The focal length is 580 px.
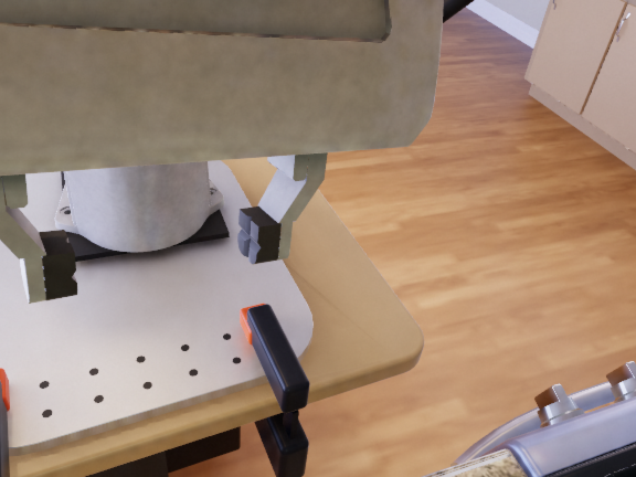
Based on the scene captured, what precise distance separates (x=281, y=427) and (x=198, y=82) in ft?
1.367

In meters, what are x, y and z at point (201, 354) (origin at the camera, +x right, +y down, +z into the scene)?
(-0.107, 0.107, 0.530)

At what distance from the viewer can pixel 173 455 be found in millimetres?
1243

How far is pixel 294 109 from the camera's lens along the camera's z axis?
18.9 cm

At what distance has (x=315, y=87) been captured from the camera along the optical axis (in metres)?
0.190

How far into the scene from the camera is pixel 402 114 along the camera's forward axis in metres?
0.214

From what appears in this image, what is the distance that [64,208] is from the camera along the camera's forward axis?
651 millimetres

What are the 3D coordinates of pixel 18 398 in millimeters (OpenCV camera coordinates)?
(-248, 132, 479)

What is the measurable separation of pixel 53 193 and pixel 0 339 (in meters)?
0.229

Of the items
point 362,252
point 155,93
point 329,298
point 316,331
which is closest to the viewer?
point 155,93

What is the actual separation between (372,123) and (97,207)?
1.514 ft

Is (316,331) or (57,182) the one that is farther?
(57,182)

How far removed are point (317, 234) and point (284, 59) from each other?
524 millimetres

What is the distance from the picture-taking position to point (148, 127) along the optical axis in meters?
0.167

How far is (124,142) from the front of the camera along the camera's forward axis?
16.5 centimetres

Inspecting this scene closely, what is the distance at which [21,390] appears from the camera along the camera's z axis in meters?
0.485

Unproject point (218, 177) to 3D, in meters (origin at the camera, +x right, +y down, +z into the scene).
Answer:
(-0.131, -0.080, 0.757)

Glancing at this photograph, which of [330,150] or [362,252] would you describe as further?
[362,252]

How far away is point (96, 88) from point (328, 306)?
0.473m

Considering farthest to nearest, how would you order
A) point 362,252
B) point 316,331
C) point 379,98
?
point 362,252, point 316,331, point 379,98

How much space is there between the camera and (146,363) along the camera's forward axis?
20.36 inches

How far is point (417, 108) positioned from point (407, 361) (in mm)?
392

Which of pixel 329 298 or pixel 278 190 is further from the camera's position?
pixel 329 298
